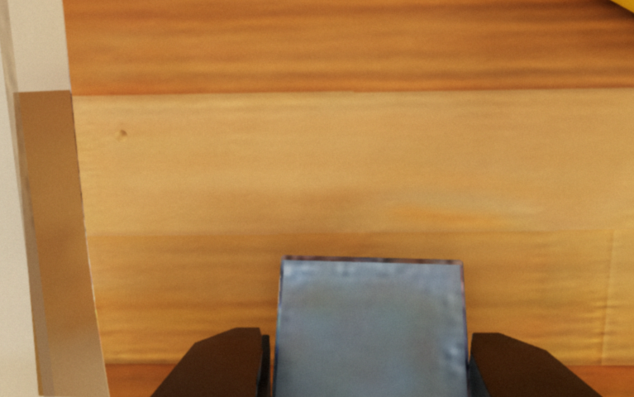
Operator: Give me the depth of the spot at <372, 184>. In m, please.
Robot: Close to 0.152 meters.
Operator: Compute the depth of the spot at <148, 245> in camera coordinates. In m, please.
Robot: It's roughly 0.157 meters from the lens.
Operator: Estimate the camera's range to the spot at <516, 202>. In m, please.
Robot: It's 0.152 meters away.
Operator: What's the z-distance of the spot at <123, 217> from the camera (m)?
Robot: The depth is 0.155 meters.
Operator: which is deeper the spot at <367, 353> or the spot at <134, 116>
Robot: The spot at <134, 116>, I'd say.
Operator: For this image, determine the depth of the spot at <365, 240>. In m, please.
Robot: Maybe 0.155 meters.
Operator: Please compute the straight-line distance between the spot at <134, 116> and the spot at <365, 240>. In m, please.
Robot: Approximately 0.055 meters.
